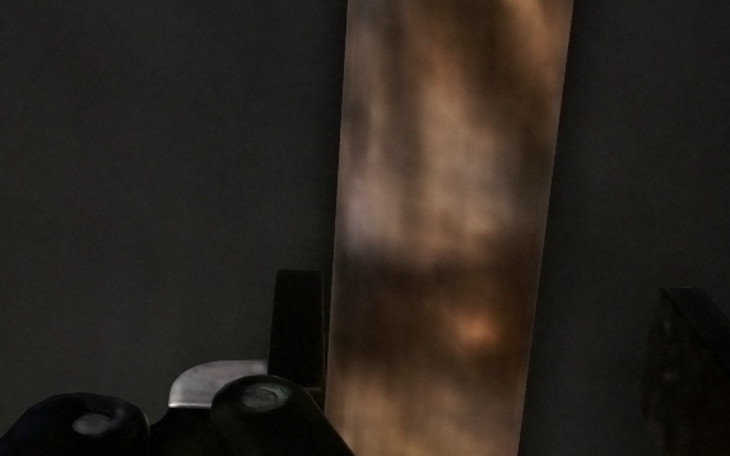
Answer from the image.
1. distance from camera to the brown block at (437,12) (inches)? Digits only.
5.7
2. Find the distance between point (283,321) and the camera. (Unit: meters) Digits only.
0.143
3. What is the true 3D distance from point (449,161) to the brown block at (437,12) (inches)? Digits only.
0.8
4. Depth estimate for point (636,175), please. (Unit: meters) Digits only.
0.190
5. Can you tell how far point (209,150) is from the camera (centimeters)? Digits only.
18.5
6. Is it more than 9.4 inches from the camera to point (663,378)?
No.
